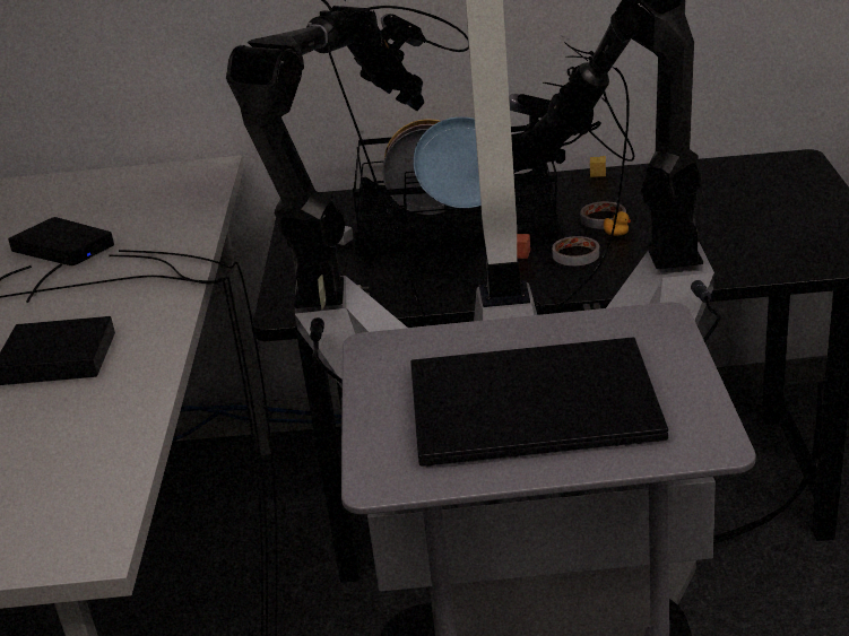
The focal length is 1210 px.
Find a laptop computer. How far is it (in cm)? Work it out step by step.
Pixel: (509, 408)
Endpoints: (415, 413), (653, 388)
Size in pixels = √((653 − 415)² + (413 − 388)²) = 239 px
Real size ≈ 31.6 cm
Distance = focal length × real size / size in pixels = 1210 × 31.6 / 239 = 160.0 cm
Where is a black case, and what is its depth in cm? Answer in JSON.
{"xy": [61, 355], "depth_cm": 191.3}
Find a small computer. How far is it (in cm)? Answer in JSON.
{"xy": [84, 245], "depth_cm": 227.7}
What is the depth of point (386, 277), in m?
2.33
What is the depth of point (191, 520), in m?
2.81
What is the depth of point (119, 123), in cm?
266.0
